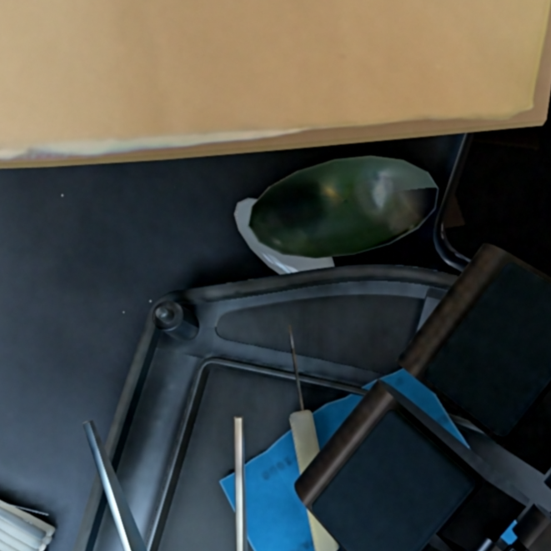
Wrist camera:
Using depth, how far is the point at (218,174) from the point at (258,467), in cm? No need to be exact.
11
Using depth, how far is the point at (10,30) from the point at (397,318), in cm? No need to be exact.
13
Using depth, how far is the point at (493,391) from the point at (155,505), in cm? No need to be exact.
15
